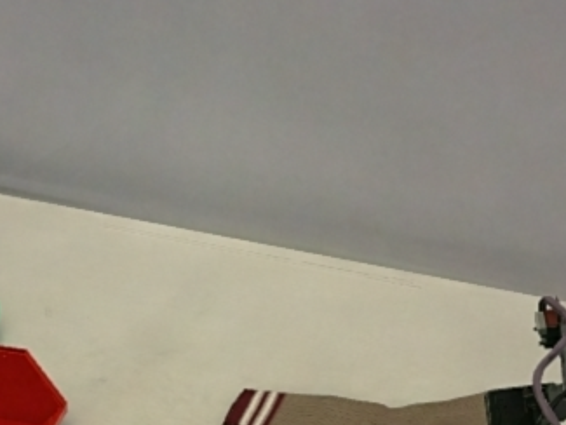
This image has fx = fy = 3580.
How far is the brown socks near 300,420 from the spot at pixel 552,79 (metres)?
0.43 m
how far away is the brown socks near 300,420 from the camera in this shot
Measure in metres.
3.43 m
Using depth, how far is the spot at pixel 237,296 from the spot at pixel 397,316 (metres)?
0.17 m
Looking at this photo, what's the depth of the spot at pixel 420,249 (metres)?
3.70 m
